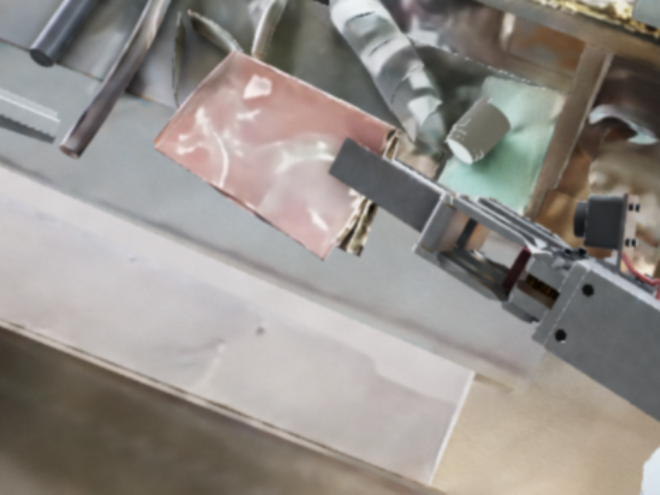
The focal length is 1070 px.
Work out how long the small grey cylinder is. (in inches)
around 2.0 in

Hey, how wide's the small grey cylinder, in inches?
around 1.3 in

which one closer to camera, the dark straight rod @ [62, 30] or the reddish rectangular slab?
the reddish rectangular slab

